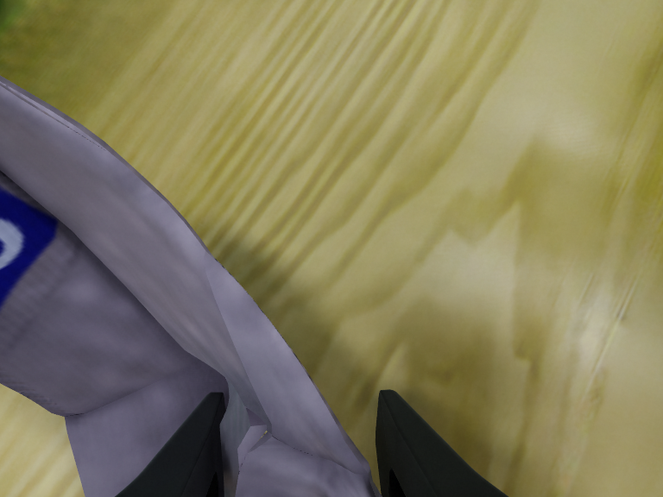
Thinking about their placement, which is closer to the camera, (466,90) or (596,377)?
(596,377)

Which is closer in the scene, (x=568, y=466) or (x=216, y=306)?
(x=216, y=306)

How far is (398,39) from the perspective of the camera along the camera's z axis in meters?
0.174

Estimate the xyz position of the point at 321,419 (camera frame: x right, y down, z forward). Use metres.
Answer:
(-0.001, 0.024, 0.077)

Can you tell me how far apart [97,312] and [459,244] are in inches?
3.95

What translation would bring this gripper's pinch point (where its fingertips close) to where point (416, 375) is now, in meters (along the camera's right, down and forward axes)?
(0.029, 0.000, 0.035)

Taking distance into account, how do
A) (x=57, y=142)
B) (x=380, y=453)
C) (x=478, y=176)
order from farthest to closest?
(x=478, y=176) → (x=380, y=453) → (x=57, y=142)

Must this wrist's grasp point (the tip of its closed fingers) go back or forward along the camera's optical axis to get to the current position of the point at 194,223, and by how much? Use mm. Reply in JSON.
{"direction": "forward", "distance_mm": 44}

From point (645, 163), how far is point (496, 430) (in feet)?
0.297

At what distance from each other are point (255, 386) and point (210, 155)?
0.314ft

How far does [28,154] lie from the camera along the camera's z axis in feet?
0.227

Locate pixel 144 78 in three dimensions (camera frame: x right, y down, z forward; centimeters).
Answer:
(-5.9, -5.3, 16.6)

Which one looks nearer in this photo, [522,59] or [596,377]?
[596,377]

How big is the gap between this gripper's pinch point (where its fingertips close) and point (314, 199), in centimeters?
6.8

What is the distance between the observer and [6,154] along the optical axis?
71mm

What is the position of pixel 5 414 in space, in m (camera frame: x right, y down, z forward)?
(-0.086, 0.044, 0.136)

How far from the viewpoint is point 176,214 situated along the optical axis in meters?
0.071

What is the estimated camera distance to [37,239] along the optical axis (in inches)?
3.25

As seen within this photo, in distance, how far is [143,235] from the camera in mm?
74

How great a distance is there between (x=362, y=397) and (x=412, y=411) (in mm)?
48

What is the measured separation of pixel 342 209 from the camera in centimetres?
15.7

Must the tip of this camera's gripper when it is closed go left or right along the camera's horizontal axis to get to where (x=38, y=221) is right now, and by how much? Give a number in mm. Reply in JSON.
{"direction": "left", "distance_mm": 39}

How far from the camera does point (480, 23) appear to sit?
0.580 feet

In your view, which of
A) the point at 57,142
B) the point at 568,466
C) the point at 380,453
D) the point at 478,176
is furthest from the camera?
the point at 478,176

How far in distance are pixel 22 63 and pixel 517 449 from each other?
18.4 centimetres

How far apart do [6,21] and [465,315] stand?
17.1 cm

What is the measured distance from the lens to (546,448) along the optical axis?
0.142 m
